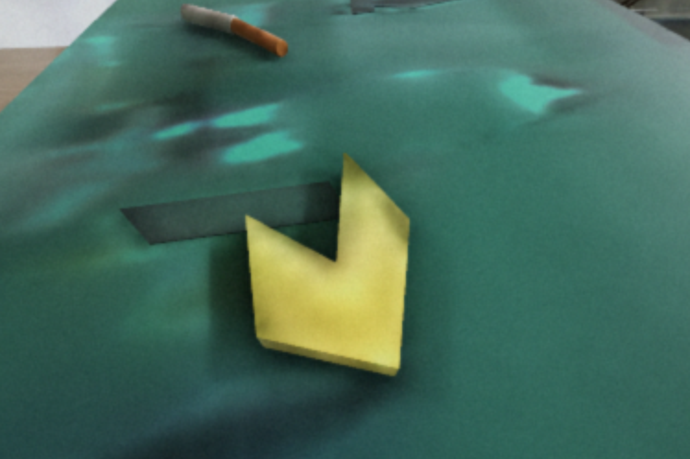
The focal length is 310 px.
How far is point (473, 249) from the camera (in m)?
0.137
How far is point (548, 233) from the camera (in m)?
0.144
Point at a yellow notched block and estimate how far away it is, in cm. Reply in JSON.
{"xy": [296, 310], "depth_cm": 10.6}
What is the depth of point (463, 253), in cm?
13.6
